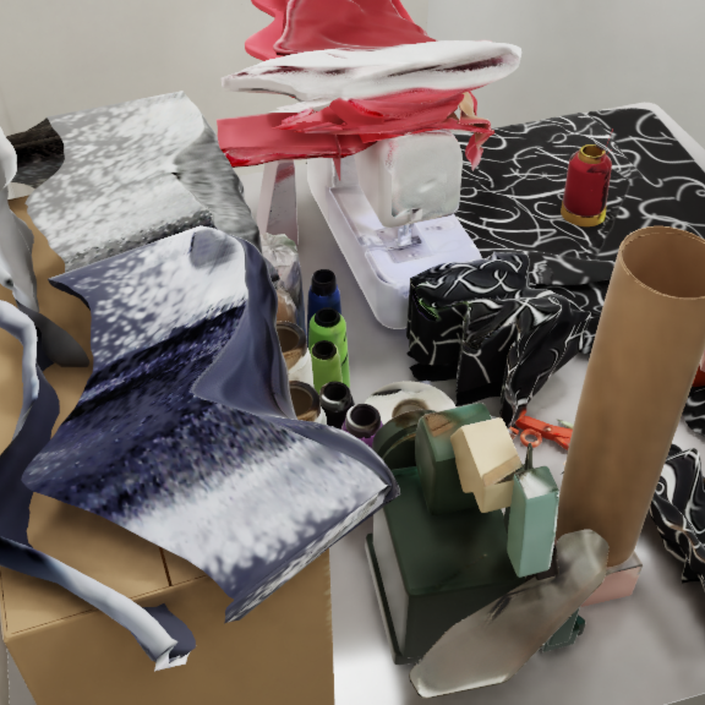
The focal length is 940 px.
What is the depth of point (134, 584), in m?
0.523
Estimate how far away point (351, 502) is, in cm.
53.0
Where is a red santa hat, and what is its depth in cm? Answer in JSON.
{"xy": [335, 29], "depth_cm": 102.4}
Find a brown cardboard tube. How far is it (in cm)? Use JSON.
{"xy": [606, 457], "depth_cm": 75.1}
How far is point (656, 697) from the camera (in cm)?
81.5
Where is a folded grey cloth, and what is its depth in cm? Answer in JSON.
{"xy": [98, 185], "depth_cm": 69.8}
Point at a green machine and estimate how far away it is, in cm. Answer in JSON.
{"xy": [490, 580], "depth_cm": 76.0}
